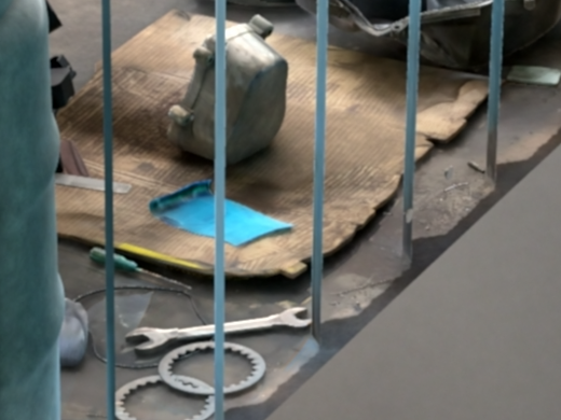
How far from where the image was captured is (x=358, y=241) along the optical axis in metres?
4.391

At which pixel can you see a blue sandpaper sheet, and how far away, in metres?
(197, 205), 4.442 metres

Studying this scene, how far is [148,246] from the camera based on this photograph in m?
4.351

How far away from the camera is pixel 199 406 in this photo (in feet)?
13.321

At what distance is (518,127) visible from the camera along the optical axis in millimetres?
4648

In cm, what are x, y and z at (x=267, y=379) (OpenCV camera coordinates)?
(-1.5, 18.8, 410.8)

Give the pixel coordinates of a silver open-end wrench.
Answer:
(155, 337)

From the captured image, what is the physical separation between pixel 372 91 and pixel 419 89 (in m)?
0.059

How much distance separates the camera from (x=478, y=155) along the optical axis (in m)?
4.583

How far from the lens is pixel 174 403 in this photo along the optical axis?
13.347ft

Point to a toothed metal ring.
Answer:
[150, 380]

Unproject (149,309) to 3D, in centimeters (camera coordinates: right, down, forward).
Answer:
(-15.0, 11.5, 425.7)

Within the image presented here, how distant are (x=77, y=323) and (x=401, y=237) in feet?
1.480

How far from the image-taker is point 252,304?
4.264m

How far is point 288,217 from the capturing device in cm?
441.5
